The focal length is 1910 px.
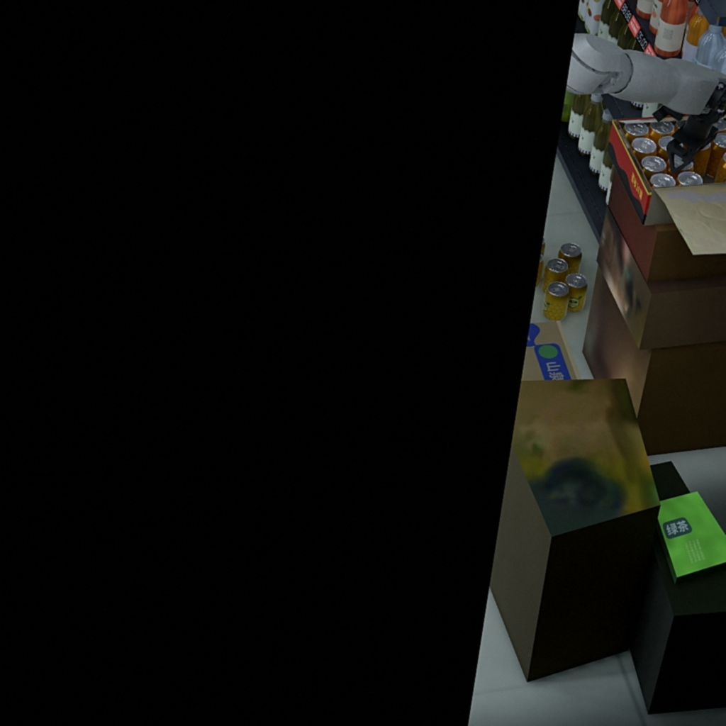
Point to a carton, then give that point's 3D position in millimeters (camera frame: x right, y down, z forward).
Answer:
(675, 308), at (731, -127, 4471)

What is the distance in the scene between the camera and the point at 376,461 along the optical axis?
10.016ft

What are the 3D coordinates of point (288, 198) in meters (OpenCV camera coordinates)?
(-0.102, -0.227, 2.639)

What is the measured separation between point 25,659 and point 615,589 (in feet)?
4.850

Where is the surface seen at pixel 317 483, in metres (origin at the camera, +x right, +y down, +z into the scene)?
(-0.073, 0.192, 3.060)

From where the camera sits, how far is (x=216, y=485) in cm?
301.3

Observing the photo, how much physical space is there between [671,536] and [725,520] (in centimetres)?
59.4

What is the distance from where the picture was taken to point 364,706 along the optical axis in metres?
3.514

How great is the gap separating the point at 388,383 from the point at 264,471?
25.3 cm

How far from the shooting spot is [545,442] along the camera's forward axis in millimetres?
4141

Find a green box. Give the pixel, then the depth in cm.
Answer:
[704, 540], 413.6 cm

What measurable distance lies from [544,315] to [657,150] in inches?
34.11

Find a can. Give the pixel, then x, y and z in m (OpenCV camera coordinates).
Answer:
[551, 313], at (0.508, -0.135, 5.159)

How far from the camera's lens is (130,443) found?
2.908 m

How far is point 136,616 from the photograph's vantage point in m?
3.196

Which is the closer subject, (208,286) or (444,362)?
(208,286)

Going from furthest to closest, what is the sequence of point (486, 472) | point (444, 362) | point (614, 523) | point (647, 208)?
point (647, 208)
point (614, 523)
point (486, 472)
point (444, 362)

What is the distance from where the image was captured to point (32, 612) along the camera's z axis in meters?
3.134

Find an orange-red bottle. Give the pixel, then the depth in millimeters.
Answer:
(672,25), 4720 millimeters

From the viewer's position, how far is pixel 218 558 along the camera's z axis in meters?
3.137

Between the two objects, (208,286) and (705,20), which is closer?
(208,286)
